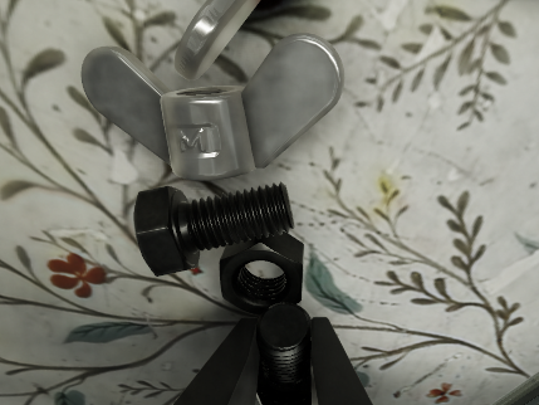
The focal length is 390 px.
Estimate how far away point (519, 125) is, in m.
0.092
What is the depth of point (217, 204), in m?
0.090
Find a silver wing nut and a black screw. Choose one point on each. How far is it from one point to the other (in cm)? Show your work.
Silver wing nut: at (250, 133), depth ≈ 7.8 cm
Black screw: at (155, 219), depth ≈ 8.4 cm
Offset in the image plane ≈ 2.7 cm
Depth offset = 8.4 − 7.8 = 0.6 cm
Distance = √(offset in the image plane² + depth offset²) = √(2.7² + 0.6²) = 2.8 cm
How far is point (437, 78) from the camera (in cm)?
8.7
